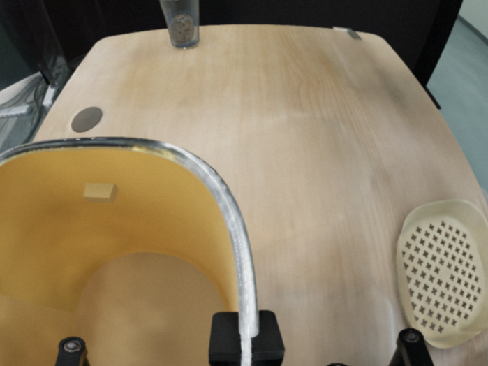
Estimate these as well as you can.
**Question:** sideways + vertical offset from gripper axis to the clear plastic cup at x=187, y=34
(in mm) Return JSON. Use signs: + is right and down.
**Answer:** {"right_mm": -68, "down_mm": -228}

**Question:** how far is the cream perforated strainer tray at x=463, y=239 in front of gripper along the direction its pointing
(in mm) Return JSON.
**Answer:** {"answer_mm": 111}

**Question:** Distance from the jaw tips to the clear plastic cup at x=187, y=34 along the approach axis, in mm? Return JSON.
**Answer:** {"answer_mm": 321}

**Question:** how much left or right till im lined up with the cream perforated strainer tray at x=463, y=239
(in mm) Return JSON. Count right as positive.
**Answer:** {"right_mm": 242}

